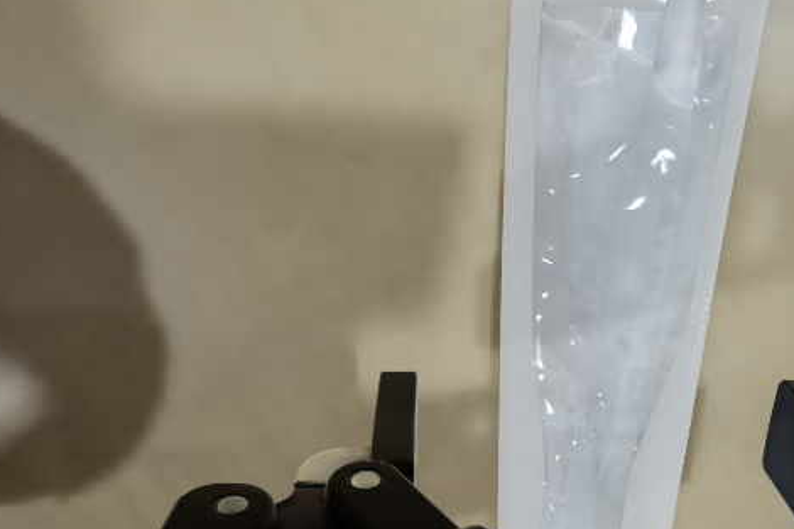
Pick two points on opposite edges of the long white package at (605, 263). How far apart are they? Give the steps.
Physical size ≈ 4.9 cm
Edge pixels: (501, 257), (717, 270)
Apparent size = √((717 - 501)² + (270 - 257)²) = 216 px
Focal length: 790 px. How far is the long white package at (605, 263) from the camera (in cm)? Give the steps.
Depth = focal length · physical size / apparent size = 790 · 4.9 / 216 = 17.9 cm
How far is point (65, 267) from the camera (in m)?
0.18
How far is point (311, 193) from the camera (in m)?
0.18
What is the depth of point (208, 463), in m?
0.20
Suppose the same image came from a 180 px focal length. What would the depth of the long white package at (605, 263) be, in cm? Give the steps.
Depth = focal length · physical size / apparent size = 180 · 4.9 / 216 = 4.1 cm
